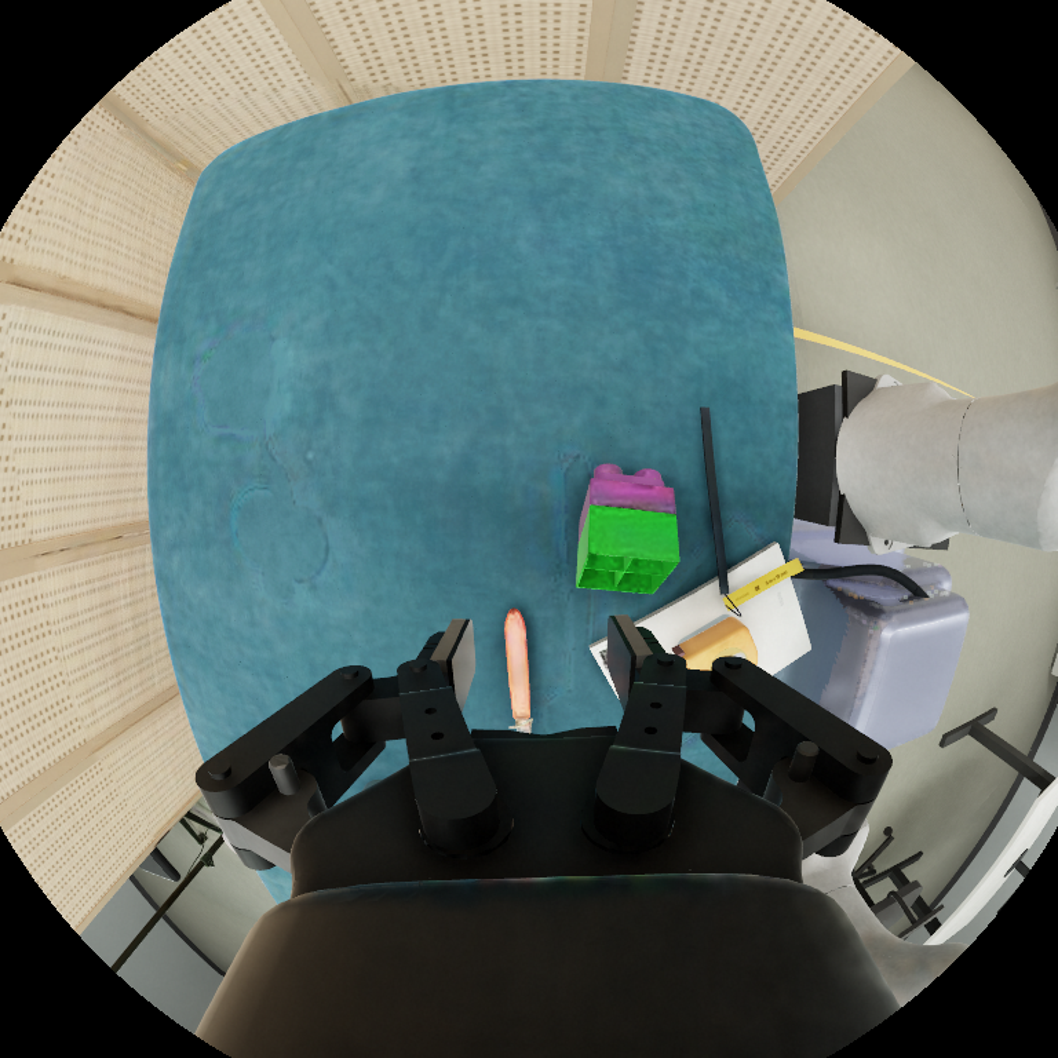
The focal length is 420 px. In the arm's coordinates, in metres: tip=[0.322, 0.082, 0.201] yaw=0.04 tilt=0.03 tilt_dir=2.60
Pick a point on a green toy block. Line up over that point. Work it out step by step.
Green toy block: at (616, 536)
Going straight down, the gripper lands at: (543, 547)
Gap right in the image: about 0.048 m
Gap up in the image: about 0.020 m
Image right, in the arm's axes = (cos(yaw), sin(yaw)) = (cos(0.04), sin(0.04)) = (0.999, 0.040)
Image up, in the arm's axes = (-sin(yaw), cos(yaw)) = (-0.040, 0.999)
Move = gap right * image right + gap up * image up = 0.048 * (0.999, 0.040) + 0.020 * (-0.040, 0.999) = (0.047, 0.022) m
Goal = tip + move = (0.322, 0.082) + (0.047, 0.022) = (0.369, 0.104) m
Length of the move = sqrt(0.047^2 + 0.022^2) = 0.052 m
Already lined up (within 0.02 m)? 0.052 >= 0.02, so no
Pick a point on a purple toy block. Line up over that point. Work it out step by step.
Purple toy block: at (659, 496)
Going straight down, the gripper lands at: (543, 547)
Gap right in the image: about 0.082 m
Gap up in the image: about 0.044 m
Image right, in the arm's axes = (cos(yaw), sin(yaw)) = (cos(0.04), sin(0.04)) = (0.999, 0.040)
Image up, in the arm's axes = (-sin(yaw), cos(yaw)) = (-0.040, 0.999)
Move = gap right * image right + gap up * image up = 0.082 * (0.999, 0.040) + 0.044 * (-0.040, 0.999) = (0.080, 0.047) m
Goal = tip + move = (0.322, 0.082) + (0.080, 0.047) = (0.402, 0.129) m
Length of the move = sqrt(0.080^2 + 0.047^2) = 0.093 m
Already lined up (within 0.02 m)? 0.093 >= 0.02, so no
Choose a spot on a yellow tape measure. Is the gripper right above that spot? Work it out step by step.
Yellow tape measure: at (768, 580)
Going straight down, the gripper lands at: (543, 547)
Gap right in the image: about 0.200 m
Gap up in the image: about -0.034 m
Image right, in the arm's axes = (cos(yaw), sin(yaw)) = (cos(0.04), sin(0.04)) = (0.999, 0.040)
Image up, in the arm's axes = (-sin(yaw), cos(yaw)) = (-0.040, 0.999)
Move = gap right * image right + gap up * image up = 0.200 * (0.999, 0.040) + (-0.034) * (-0.040, 0.999) = (0.201, -0.026) m
Goal = tip + move = (0.322, 0.082) + (0.201, -0.026) = (0.523, 0.056) m
Length of the move = sqrt(0.201^2 + (-0.026)^2) = 0.203 m
Lined up (within 0.02 m)? 0.203 >= 0.02, so no
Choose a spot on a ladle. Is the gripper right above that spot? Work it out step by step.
Ladle: at (521, 725)
Going straight down, the gripper lands at: (543, 547)
Gap right in the image: about -0.021 m
Gap up in the image: about -0.151 m
Image right, in the arm's axes = (cos(yaw), sin(yaw)) = (cos(0.04), sin(0.04)) = (0.999, 0.040)
Image up, in the arm's axes = (-sin(yaw), cos(yaw)) = (-0.040, 0.999)
Move = gap right * image right + gap up * image up = -0.021 * (0.999, 0.040) + (-0.151) * (-0.040, 0.999) = (-0.015, -0.152) m
Goal = tip + move = (0.322, 0.082) + (-0.015, -0.152) = (0.307, -0.070) m
Length of the move = sqrt((-0.015)^2 + (-0.152)^2) = 0.153 m
Lined up (within 0.02 m)? 0.153 >= 0.02, so no
